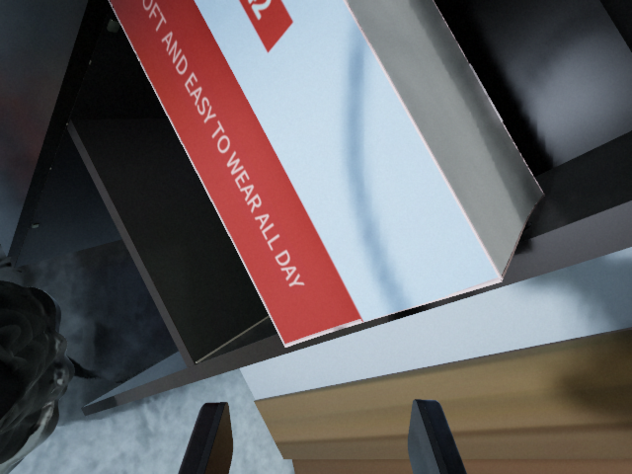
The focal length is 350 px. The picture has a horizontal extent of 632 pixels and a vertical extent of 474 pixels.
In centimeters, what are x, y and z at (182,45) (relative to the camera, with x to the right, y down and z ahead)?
(-6.5, -9.2, 17.0)

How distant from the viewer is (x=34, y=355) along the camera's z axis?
54.0 centimetres

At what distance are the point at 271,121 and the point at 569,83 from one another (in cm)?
39.3

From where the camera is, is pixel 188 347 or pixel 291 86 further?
pixel 188 347

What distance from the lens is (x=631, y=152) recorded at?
0.24 metres

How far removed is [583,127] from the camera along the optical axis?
0.39m

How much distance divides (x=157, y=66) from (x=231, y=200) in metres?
0.08

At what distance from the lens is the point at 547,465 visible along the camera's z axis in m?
0.53

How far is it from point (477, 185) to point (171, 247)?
359 mm

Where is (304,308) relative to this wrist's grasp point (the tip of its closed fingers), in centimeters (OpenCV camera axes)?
(-0.7, -2.0, 5.7)

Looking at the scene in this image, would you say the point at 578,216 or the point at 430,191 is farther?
the point at 578,216

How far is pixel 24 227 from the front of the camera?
564mm

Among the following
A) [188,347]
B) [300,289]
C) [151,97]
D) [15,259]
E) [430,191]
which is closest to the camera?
[430,191]

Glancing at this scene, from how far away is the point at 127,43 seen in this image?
0.34 m

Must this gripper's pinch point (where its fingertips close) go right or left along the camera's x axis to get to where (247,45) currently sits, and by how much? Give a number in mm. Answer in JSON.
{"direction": "left", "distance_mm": 30}

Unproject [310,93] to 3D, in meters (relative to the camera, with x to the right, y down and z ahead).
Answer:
(-0.002, -0.055, 0.135)

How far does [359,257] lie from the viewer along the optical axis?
0.454 feet

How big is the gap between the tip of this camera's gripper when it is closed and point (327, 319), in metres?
0.05

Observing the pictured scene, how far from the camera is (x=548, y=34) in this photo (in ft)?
1.25

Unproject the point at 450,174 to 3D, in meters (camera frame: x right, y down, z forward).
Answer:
(0.045, -0.021, 0.119)

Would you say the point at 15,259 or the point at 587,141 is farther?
the point at 15,259

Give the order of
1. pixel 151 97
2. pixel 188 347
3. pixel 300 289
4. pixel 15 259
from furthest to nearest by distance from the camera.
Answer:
pixel 15 259 → pixel 151 97 → pixel 188 347 → pixel 300 289

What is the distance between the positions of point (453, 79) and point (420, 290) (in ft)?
0.41

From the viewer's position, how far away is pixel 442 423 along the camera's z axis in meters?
0.09

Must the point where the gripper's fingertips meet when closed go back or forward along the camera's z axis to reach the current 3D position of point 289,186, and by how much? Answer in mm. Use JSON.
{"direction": "forward", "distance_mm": 45}

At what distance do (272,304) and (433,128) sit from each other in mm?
110

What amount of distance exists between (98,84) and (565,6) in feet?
1.61
